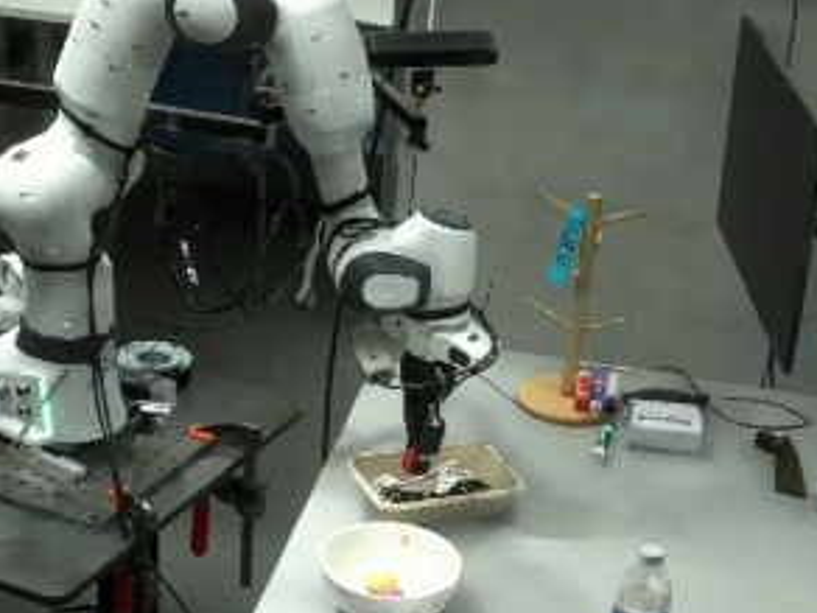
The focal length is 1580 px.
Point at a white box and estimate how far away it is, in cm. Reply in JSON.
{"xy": [661, 432], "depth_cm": 240.7}
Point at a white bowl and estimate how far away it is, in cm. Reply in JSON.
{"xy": [426, 589], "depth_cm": 199.6}
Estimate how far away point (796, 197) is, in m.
2.29
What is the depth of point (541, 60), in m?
3.02
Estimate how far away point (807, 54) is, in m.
2.94
